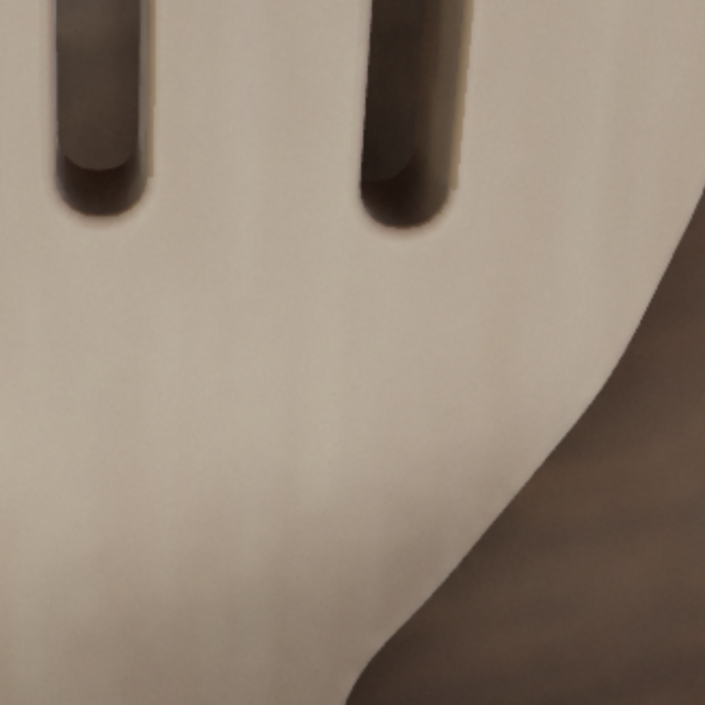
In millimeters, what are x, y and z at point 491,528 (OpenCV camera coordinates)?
(8, 10, 103)

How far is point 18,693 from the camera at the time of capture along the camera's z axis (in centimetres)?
6.2

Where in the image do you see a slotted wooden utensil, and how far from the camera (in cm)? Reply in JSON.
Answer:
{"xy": [176, 613], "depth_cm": 6.2}

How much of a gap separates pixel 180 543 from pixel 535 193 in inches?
0.66

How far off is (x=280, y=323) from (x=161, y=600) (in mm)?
11

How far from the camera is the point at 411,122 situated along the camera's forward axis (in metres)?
0.095

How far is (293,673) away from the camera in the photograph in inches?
2.49

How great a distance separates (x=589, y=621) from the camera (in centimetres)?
10.6

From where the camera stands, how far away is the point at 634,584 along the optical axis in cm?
10.5

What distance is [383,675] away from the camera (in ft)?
0.347

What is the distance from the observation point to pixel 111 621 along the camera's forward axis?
6.1 cm

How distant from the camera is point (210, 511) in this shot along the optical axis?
0.199 feet

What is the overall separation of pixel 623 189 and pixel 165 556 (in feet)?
0.065

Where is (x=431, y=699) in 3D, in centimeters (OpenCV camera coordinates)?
(0.5, 2.1, 10.7)
